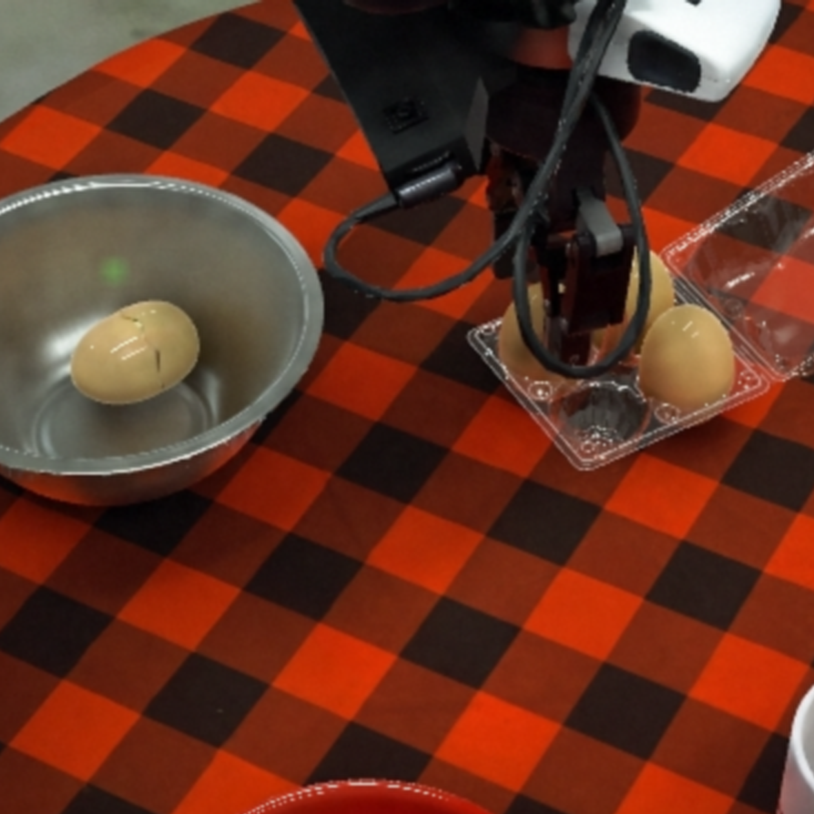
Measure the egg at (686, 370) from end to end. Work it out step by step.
Actual size ≈ 4.8 cm
Endpoints: (686, 304), (686, 407)
Size in pixels = 407 − 304 = 103 px
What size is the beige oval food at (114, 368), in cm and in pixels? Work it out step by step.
Actual size ≈ 4.1 cm
Endpoints: (88, 328), (135, 401)
Size in pixels = √((135 − 88)² + (401 − 328)²) = 87 px
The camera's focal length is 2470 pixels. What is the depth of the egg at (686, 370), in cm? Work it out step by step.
Depth = focal length × actual size ÷ size in pixels = 2470 × 4.8 ÷ 103 = 115.1 cm
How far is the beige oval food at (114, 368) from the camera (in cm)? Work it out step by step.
Depth = focal length × actual size ÷ size in pixels = 2470 × 4.1 ÷ 87 = 116.4 cm
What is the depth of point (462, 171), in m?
0.965
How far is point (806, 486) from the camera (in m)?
1.159
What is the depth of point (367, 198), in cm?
130.1
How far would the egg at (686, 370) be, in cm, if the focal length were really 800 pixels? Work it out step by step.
Depth = focal length × actual size ÷ size in pixels = 800 × 4.8 ÷ 103 = 37.3 cm
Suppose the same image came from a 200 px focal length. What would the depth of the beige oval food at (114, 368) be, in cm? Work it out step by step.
Depth = focal length × actual size ÷ size in pixels = 200 × 4.1 ÷ 87 = 9.4 cm
